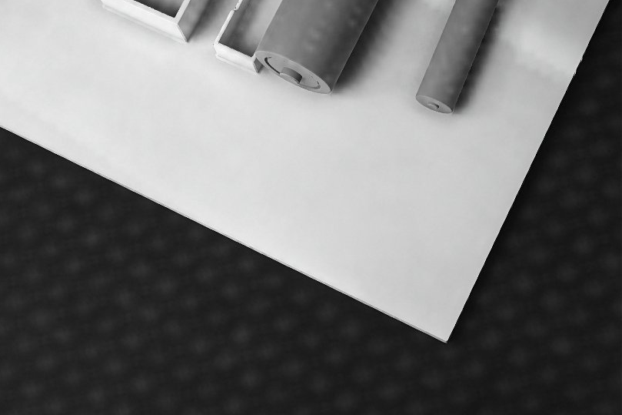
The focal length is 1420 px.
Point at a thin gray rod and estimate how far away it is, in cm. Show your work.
Pixel: (465, 31)
Opposite edges: (439, 39), (475, 54)
Apparent span = √((475 − 439)² + (54 − 39)²) = 39 px
Real span ≈ 1.5 cm
Distance from the camera = focal length × real span ÷ apparent span = 1420 × 1.5 ÷ 39 = 54.6 cm
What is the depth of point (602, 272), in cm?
52.2
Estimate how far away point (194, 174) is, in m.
0.550
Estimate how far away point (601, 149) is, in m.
0.535
